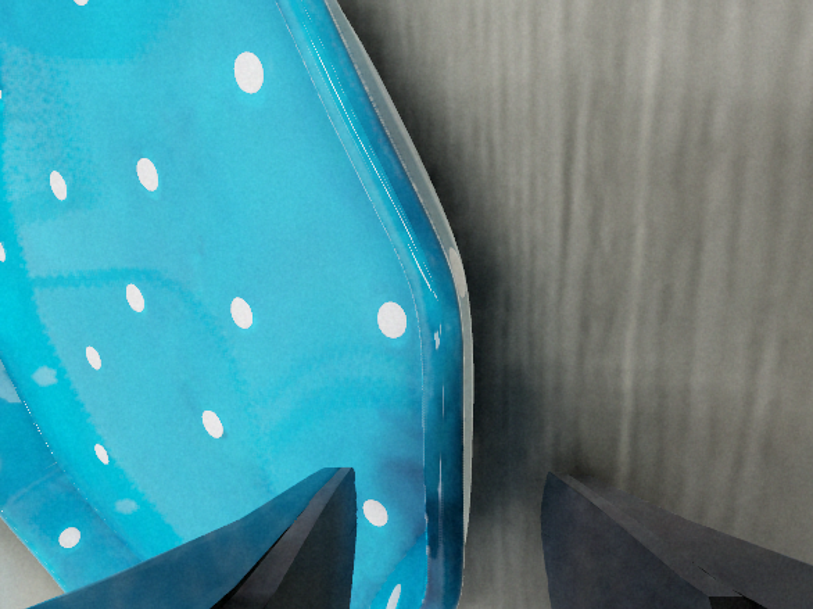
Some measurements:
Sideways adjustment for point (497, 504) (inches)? 0.3 inches to the right
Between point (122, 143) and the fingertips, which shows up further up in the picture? point (122, 143)
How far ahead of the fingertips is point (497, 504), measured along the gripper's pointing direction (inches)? roughly 0.3 inches
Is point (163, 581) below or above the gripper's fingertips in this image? below
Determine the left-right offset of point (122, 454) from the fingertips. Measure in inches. 3.7 inches to the left
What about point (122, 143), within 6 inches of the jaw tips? yes
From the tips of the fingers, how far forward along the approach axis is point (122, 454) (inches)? roughly 2.1 inches
